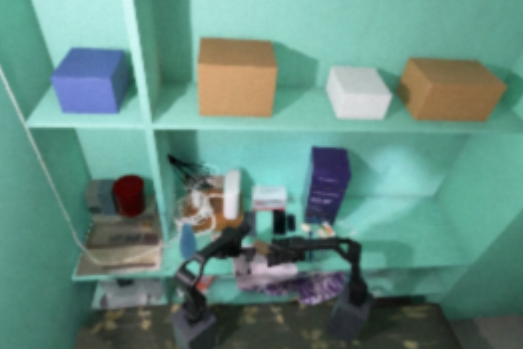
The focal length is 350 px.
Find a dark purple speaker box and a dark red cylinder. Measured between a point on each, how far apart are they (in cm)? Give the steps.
Dark purple speaker box: pixel (334, 168), depth ≈ 170.5 cm
Dark red cylinder: pixel (122, 192), depth ≈ 167.4 cm
Offset across the image ≈ 103.5 cm
Depth offset = 170.5 - 167.4 = 3.1 cm
Total distance = √(offset across the image² + depth offset²) = √(103.5² + 3.1²) = 103.5 cm
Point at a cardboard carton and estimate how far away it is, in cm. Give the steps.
Pixel: (252, 62)
Edge pixels: (197, 77), (275, 77)
Apparent size = 275 - 197 = 78 px
True size ≈ 27.6 cm
Depth = focal length × true size / apparent size = 350 × 27.6 / 78 = 123.8 cm
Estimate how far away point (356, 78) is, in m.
1.435
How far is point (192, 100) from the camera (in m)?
1.392
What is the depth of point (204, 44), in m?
1.296
